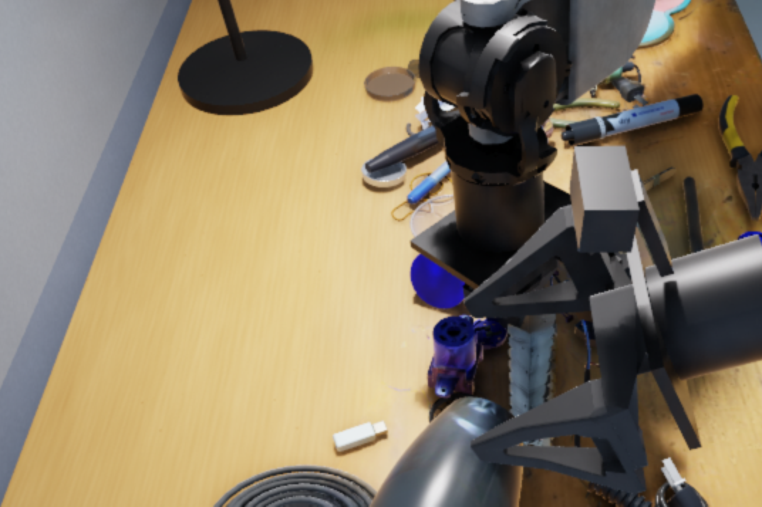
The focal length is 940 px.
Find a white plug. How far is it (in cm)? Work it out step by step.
Pixel: (360, 436)
Edge pixels: (335, 443), (386, 426)
Apparent size = √((386 − 335)² + (443 − 426)²) = 54 px
True size ≈ 3.6 cm
Distance from the camera = focal length × true size ÷ apparent size = 940 × 3.6 ÷ 54 = 62.7 cm
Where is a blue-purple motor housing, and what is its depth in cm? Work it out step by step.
Pixel: (457, 331)
Edge pixels: (451, 394), (461, 315)
Apparent size = √((461 − 451)² + (394 − 315)²) = 80 px
True size ≈ 5.5 cm
Distance from the camera = focal length × true size ÷ apparent size = 940 × 5.5 ÷ 80 = 64.6 cm
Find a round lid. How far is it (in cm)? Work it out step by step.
Pixel: (394, 77)
Edge pixels: (364, 84), (415, 84)
Apparent size = 415 − 364 = 51 px
True size ≈ 5.1 cm
Distance from the camera = focal length × true size ÷ apparent size = 940 × 5.1 ÷ 51 = 94.0 cm
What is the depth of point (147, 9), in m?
1.003
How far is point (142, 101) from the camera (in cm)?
98.1
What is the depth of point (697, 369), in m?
0.435
